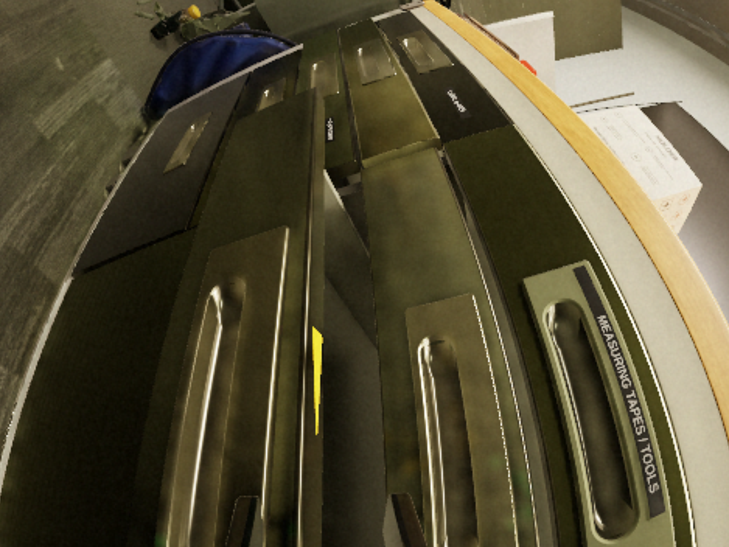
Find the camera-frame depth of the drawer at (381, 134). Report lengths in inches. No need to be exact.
Its depth is about 16 inches.
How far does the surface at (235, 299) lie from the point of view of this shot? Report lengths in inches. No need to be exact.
Approximately 7 inches.
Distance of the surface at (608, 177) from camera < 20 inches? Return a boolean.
True
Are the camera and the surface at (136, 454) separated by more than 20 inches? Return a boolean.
False
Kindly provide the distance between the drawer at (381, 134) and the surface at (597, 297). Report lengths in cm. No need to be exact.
The distance is about 28 centimeters.
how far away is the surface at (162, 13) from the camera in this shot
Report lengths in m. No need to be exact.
The surface at (162, 13) sits about 1.15 meters away.
